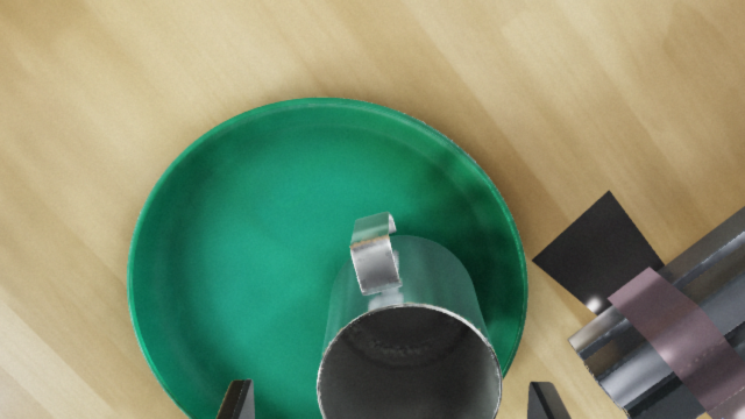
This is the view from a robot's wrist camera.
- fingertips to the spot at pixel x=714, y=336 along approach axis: 5.2cm.
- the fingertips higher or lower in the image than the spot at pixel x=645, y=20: Lower.
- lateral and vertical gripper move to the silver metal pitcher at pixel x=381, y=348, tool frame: Left 0.2cm, down 3.4cm.
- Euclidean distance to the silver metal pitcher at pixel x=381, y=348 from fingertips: 9.9cm.
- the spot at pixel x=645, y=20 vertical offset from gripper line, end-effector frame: Up 12.4cm.
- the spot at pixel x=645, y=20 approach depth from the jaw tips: 10.0cm.
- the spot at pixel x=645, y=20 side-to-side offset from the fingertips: Right 11.6cm.
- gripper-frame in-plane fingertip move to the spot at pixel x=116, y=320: Left 13.7cm, down 2.3cm.
